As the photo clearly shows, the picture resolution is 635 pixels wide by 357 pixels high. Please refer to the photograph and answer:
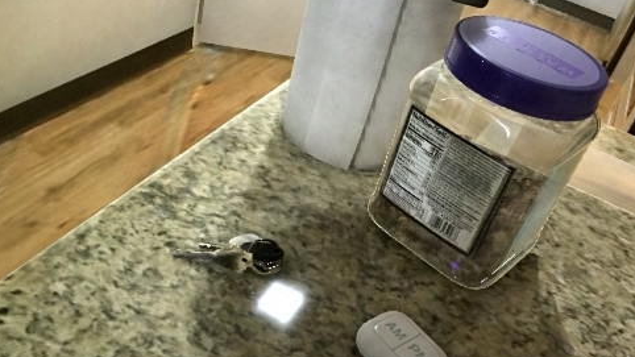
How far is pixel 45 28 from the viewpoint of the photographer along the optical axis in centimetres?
204.6

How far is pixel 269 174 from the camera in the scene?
57.6 centimetres

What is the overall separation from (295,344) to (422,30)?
274 millimetres

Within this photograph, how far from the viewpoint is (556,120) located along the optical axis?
0.437m

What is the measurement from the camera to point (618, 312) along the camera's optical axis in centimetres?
53.2

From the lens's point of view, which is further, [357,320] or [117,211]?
[117,211]

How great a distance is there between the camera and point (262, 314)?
44.6 cm

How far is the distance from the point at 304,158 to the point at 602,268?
0.282 metres

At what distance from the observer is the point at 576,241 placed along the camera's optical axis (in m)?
0.600

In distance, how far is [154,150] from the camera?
220.8 cm

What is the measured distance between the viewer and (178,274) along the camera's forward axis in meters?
0.458

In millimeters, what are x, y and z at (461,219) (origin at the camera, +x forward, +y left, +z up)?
(484, -106, -30)

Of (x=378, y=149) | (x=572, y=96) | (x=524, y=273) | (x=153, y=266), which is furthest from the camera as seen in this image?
(x=378, y=149)

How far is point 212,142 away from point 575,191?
0.368 metres

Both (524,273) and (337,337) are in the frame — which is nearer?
(337,337)

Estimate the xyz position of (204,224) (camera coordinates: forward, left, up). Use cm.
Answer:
(50.6, 8.6, -3.5)

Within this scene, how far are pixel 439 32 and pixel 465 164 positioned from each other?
14.2 cm
